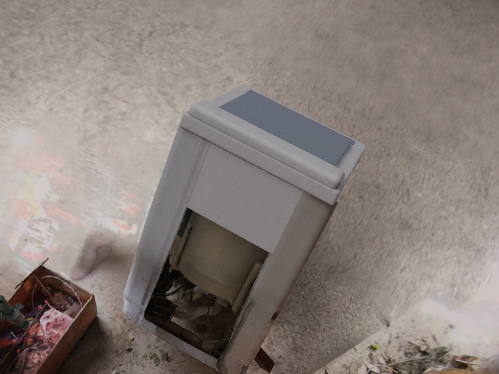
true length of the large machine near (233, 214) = 1.0 m
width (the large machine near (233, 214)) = 0.6 m
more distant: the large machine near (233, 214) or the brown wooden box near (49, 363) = The brown wooden box
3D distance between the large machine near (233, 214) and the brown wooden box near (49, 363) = 1.0 m
